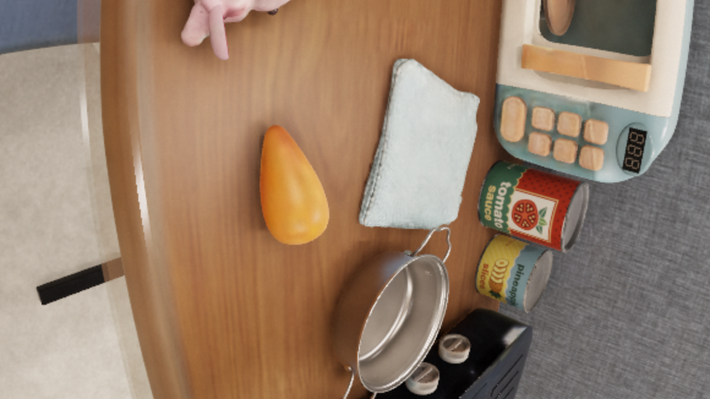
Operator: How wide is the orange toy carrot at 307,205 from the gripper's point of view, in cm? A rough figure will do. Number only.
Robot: 3
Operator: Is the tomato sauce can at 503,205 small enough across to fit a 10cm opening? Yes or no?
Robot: yes
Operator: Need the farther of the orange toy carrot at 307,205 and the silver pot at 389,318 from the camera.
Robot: silver pot
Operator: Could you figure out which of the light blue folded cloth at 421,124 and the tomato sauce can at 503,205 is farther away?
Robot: tomato sauce can
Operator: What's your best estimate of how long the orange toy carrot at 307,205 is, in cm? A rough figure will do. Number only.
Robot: 6
